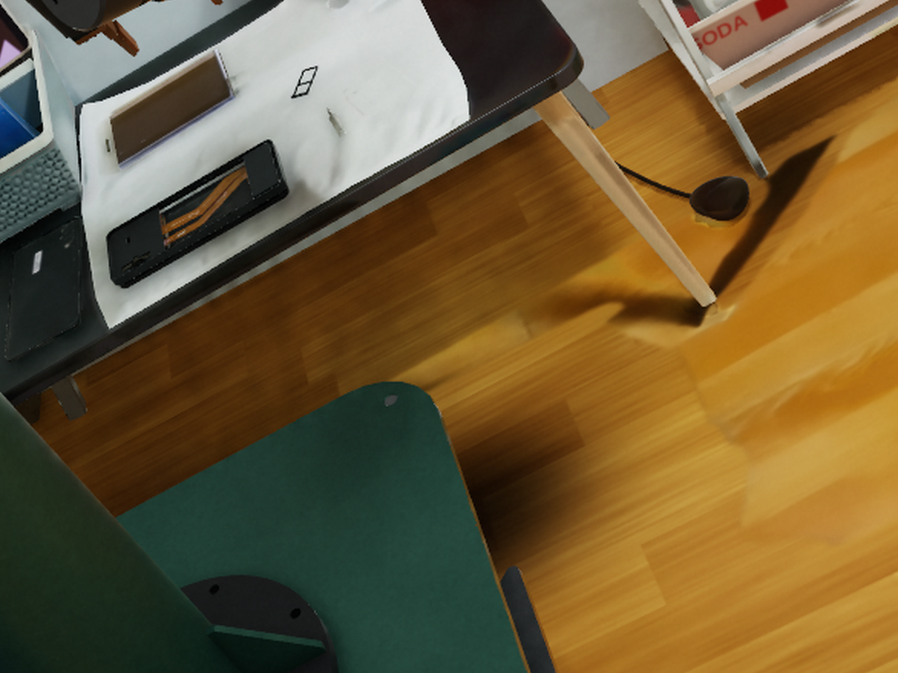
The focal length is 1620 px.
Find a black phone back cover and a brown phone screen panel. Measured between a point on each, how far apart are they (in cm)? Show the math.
Black phone back cover: at (36, 281), depth ~ 154.4 cm
Brown phone screen panel: at (154, 129), depth ~ 163.6 cm
Gap in the image plane ~ 18.1 cm
Depth gap = 163.6 - 154.4 = 9.2 cm
Total distance = sqrt(gap in the image plane**2 + depth gap**2) = sqrt(18.1**2 + 9.2**2) = 20.3 cm
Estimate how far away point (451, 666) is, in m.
1.072
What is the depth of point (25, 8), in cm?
175.6
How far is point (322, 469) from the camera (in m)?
1.278
